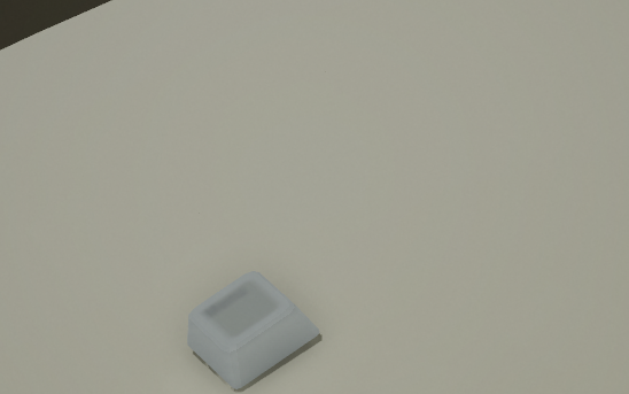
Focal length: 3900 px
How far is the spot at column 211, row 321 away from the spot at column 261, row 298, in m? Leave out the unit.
0.008

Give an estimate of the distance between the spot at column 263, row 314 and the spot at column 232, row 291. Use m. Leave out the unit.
0.009

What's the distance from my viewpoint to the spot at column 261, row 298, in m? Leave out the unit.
0.595

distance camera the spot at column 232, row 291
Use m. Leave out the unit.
0.599

